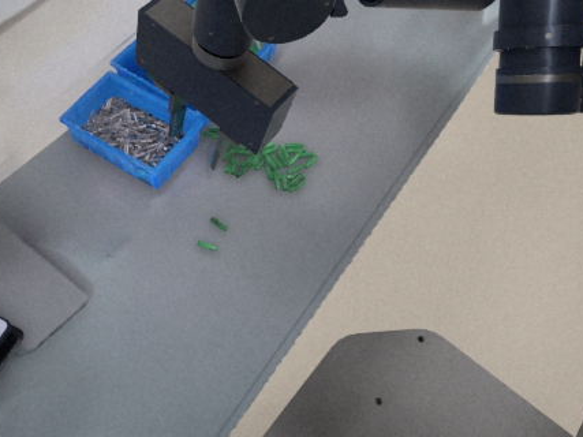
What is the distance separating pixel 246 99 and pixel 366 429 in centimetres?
65.3

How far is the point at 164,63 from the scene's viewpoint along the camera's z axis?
0.588 meters

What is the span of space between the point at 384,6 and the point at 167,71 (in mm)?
235

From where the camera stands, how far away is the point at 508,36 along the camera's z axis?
52.9 cm

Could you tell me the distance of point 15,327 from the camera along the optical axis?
639 mm

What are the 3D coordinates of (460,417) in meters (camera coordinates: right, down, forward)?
(0.287, 0.337, 1.019)

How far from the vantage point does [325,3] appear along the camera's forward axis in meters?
0.402

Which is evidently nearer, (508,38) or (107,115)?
(508,38)

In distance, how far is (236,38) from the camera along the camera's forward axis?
1.678 ft

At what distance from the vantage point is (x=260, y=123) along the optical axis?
565 mm

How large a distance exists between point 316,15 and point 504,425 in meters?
0.857

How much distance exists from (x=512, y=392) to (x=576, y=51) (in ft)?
2.316

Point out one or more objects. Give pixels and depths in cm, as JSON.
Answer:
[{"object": "black phone", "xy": [0, 354], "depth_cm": 62.3}, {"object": "blue bin", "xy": [142, 172], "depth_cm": 73.1}]

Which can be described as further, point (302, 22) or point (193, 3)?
point (193, 3)

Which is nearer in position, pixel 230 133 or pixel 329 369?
pixel 230 133

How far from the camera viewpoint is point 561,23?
51.1 centimetres

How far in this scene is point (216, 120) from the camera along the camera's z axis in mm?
603

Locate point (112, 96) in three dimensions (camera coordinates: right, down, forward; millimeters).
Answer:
(-238, -162, 794)
